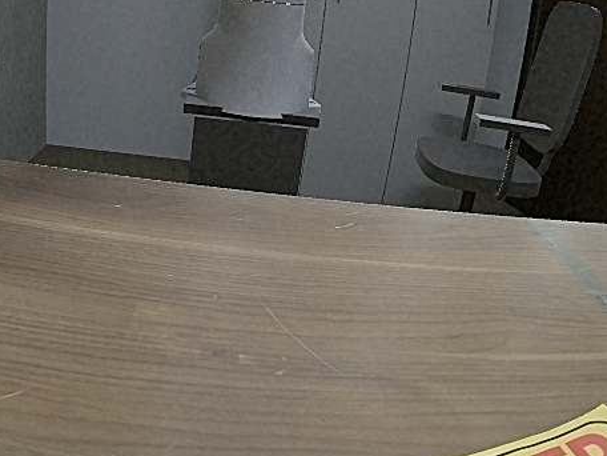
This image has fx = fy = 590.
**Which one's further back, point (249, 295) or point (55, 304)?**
point (249, 295)

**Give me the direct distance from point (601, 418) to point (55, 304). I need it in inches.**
11.5 inches

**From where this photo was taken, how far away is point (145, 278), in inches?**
13.6 inches

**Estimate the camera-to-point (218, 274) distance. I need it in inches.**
14.4 inches

